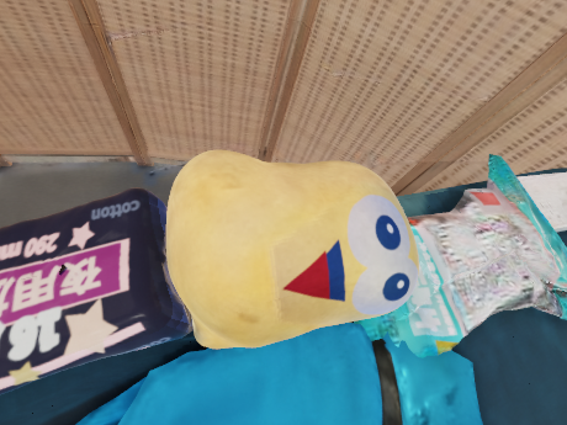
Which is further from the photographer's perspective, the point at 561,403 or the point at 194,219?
the point at 561,403

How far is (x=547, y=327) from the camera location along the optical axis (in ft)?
0.84

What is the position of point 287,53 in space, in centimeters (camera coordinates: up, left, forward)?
(43.2, -1.0, 68.8)

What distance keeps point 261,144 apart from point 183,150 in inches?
12.99

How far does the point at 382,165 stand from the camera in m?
0.83

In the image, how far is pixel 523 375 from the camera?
8.95 inches

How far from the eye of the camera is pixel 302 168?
0.500 ft

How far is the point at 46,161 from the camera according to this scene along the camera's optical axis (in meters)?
0.98

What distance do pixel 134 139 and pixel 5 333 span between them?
102.3 centimetres

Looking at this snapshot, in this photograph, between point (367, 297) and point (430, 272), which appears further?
point (430, 272)

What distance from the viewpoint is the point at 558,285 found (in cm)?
24.0

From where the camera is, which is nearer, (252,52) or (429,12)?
(429,12)

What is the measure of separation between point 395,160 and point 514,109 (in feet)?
0.95

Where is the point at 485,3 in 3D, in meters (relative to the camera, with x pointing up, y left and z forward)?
(0.379, -0.363, 0.469)

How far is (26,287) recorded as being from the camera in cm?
12.3

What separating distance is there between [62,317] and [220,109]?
0.84 m

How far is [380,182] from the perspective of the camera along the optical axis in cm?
16.3

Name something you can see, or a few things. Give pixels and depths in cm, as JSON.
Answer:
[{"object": "yellow plush toy", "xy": [247, 212], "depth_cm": 11.4}]
